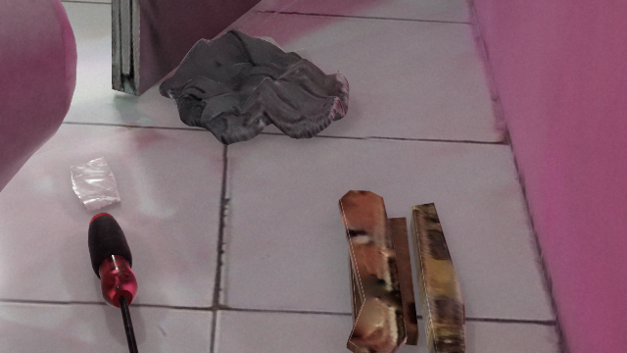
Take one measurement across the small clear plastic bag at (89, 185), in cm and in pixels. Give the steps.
Real size ~ 4.1 cm
Edge pixels: (72, 191), (114, 178)
Size in pixels = sqrt((114 - 72)**2 + (191 - 178)**2) = 44 px
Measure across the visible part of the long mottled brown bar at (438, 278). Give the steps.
Real size ~ 3.3 cm
Edge pixels: (417, 282), (457, 276)
Size in pixels = sqrt((457 - 417)**2 + (282 - 276)**2) = 40 px
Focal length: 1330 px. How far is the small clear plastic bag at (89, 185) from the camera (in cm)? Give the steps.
Distance = focal length * real size / size in pixels = 1330 * 4.1 / 44 = 123.9 cm
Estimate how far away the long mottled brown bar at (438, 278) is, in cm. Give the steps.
Distance = focal length * real size / size in pixels = 1330 * 3.3 / 40 = 109.7 cm
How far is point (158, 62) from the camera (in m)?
1.369
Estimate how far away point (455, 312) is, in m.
1.045
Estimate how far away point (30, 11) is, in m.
0.597
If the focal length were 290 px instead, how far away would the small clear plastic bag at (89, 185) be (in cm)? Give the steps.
Distance = focal length * real size / size in pixels = 290 * 4.1 / 44 = 27.0 cm
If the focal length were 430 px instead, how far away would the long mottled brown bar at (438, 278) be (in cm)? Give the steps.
Distance = focal length * real size / size in pixels = 430 * 3.3 / 40 = 35.5 cm
